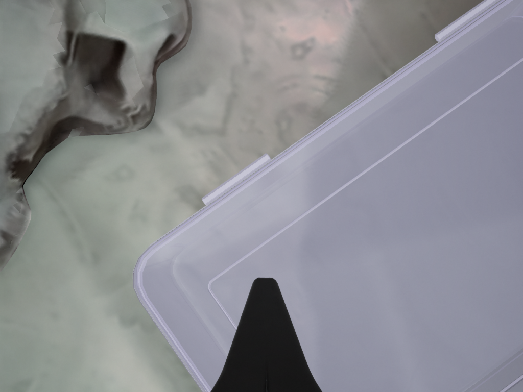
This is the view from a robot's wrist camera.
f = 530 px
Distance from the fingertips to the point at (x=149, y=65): 0.078 m.
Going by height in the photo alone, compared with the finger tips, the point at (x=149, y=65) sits higher.
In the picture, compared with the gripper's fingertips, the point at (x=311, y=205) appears higher.
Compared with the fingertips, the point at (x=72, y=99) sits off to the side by 0.056 m left.
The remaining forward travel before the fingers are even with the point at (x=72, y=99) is 0.057 m.
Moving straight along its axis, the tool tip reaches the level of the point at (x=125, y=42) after 0.061 m.
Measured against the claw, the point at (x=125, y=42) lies left.
